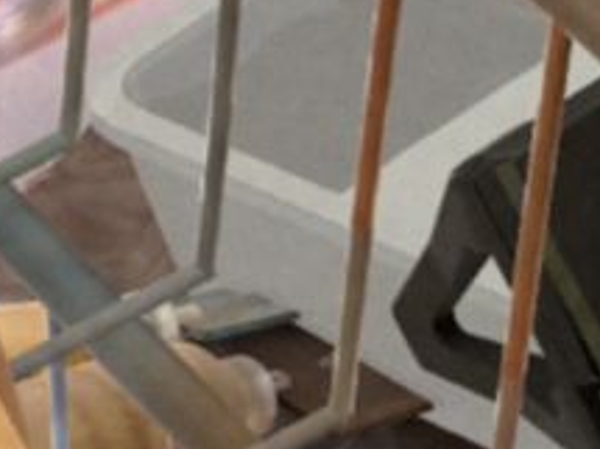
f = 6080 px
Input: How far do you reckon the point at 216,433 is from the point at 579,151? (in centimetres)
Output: 30 centimeters.
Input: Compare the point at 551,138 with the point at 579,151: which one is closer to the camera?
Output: The point at 551,138.
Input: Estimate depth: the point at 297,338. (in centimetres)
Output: 125 centimeters.
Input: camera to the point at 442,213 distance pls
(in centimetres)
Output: 112 centimeters.
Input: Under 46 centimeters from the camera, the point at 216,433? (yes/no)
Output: No.
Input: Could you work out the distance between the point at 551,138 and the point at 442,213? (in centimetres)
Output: 46 centimeters.
